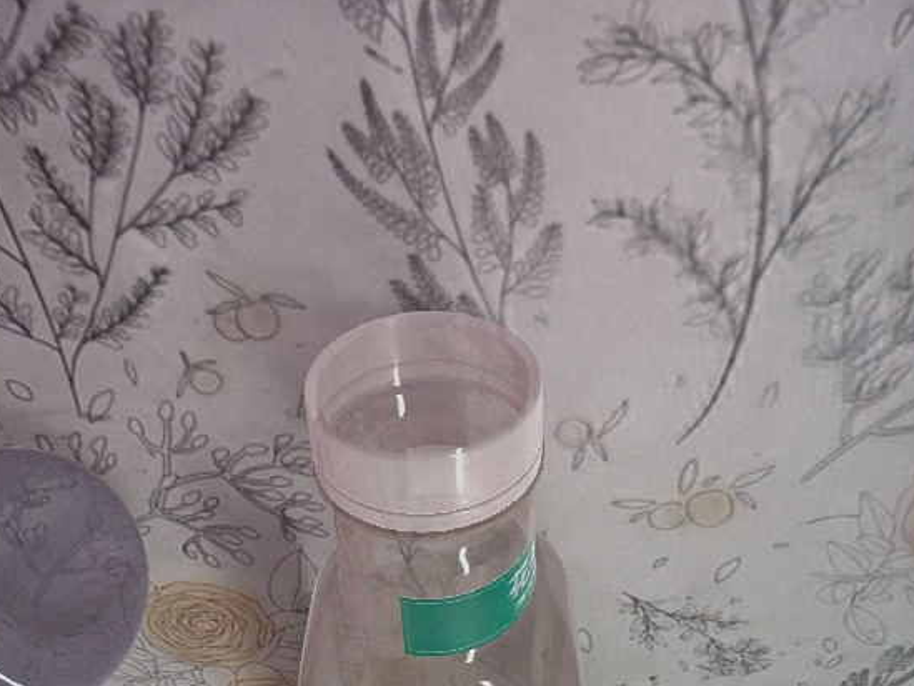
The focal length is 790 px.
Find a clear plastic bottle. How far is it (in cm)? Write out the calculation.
Location: (393, 646)
Opposite edges: (303, 651), (581, 651)
Span in the image = 581 - 303 = 278 px
Real span ~ 5.6 cm
Distance = focal length * real span / span in the image = 790 * 5.6 / 278 = 15.9 cm
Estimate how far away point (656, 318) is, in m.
0.158
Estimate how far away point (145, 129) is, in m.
0.138
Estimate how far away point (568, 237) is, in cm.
14.8
